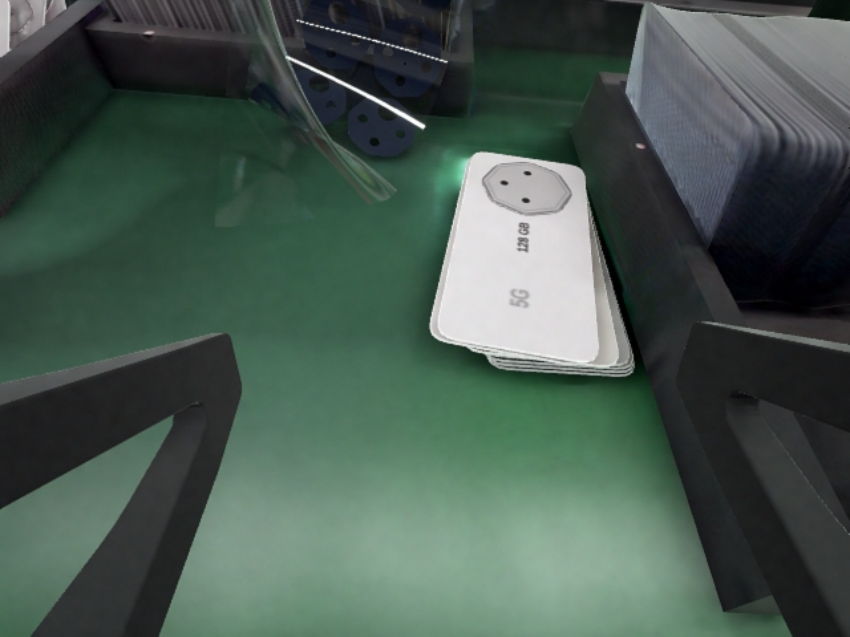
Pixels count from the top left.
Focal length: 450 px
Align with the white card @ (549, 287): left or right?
right
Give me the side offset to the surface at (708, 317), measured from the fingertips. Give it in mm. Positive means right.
+112
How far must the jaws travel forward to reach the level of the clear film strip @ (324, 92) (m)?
0.299
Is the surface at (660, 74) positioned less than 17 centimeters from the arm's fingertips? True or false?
False.
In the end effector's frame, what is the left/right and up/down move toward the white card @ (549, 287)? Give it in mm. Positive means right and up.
[+57, -46]
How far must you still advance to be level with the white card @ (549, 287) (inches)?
5.4
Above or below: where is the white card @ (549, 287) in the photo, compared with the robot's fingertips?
Above.
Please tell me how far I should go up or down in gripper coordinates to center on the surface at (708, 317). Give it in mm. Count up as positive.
-40
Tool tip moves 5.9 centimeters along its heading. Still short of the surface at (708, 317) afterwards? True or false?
True.
